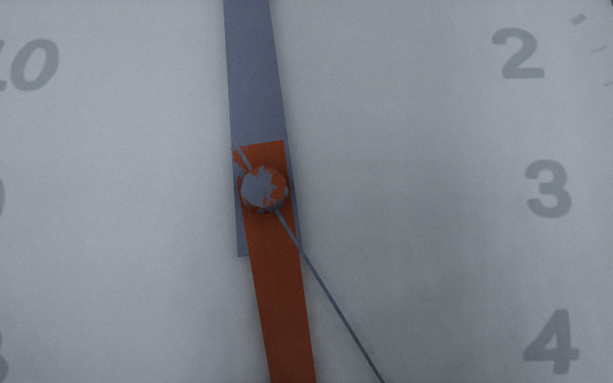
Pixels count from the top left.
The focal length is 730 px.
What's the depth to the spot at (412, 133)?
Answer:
8 centimetres.
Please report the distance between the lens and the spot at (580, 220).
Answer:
7 centimetres.
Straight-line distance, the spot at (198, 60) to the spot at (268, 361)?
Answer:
3 centimetres.
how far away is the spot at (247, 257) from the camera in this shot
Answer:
7 centimetres.
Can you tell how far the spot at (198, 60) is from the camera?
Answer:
8 centimetres.
